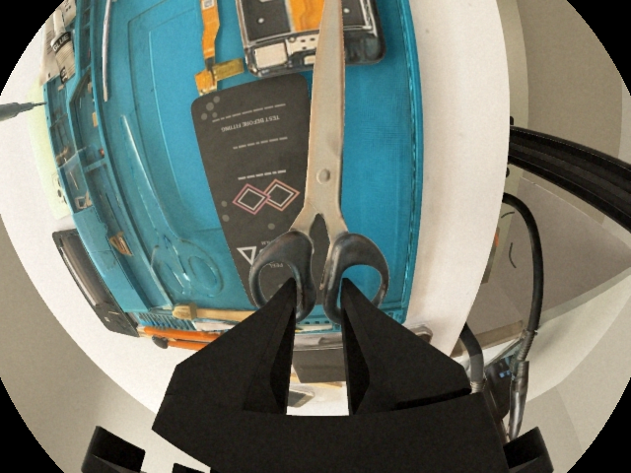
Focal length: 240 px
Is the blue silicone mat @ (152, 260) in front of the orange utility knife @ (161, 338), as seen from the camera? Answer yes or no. Yes.
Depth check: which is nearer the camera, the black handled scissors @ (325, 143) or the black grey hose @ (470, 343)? black handled scissors
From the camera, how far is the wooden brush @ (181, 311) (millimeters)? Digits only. 187
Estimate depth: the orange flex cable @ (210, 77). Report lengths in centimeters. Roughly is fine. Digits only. 11
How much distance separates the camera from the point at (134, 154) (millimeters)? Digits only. 129
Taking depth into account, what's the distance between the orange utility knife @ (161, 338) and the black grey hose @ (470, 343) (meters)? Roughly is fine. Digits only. 0.36
